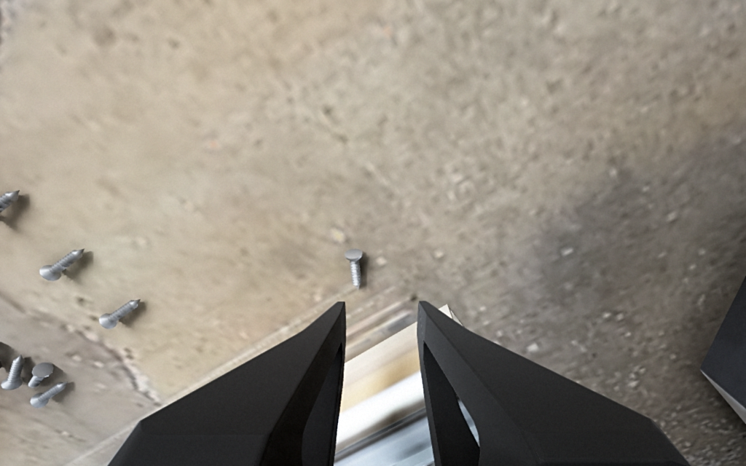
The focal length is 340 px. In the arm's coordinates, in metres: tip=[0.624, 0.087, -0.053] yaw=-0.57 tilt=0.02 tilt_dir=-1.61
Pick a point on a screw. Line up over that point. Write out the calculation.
Screw: at (356, 272)
Going straight down, the gripper lands at: (379, 271)
Gap right in the image ~ -0.010 m
Gap up in the image ~ 0.002 m
Image right, in the arm's axes = (cos(yaw), sin(yaw)) = (cos(-0.57), sin(-0.57)) = (0.842, -0.540)
Image up, in the arm's axes = (-sin(yaw), cos(yaw)) = (0.540, 0.842)
Move = gap right * image right + gap up * image up = -0.010 * (0.842, -0.540) + 0.002 * (0.540, 0.842) = (-0.007, 0.007) m
Target = tip + move = (0.624, 0.087) + (-0.007, 0.007) = (0.617, 0.094) m
Length of the move = sqrt((-0.007)**2 + 0.007**2) = 0.010 m
Already lined up (within 0.02 m)? 0.010 < 0.02, so yes
